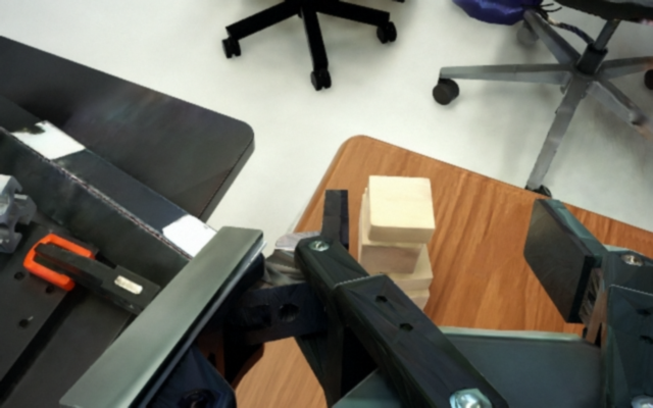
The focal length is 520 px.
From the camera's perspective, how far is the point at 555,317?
307 mm

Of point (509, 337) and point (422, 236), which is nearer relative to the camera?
point (509, 337)

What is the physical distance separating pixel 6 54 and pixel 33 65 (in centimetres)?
3.2

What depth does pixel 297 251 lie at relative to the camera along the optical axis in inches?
4.74

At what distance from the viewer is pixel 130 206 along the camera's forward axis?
376 millimetres

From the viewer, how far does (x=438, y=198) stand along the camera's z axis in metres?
0.353

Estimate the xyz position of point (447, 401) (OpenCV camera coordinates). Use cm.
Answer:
(1.7, 2.8, 7.3)

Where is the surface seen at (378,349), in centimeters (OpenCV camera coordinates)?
(0.9, 2.4, 8.6)

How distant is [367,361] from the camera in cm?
10.5

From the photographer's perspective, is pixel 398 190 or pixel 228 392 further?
pixel 398 190

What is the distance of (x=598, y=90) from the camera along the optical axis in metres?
1.288

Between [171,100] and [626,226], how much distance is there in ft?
1.216

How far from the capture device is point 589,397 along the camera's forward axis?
83mm

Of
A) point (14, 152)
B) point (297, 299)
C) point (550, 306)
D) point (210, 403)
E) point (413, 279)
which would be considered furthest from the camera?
point (14, 152)

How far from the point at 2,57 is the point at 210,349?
503 mm

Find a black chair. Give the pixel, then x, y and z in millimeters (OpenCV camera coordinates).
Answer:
[313,28], at (-36, -500, 1473)

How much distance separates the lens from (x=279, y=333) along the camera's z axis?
0.399ft

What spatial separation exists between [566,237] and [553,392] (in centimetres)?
6.5

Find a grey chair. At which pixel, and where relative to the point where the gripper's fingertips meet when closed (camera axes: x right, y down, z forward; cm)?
[573, 65], offset (58.5, -35.1, 112.9)

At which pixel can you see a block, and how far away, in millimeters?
[388,203], 243 millimeters
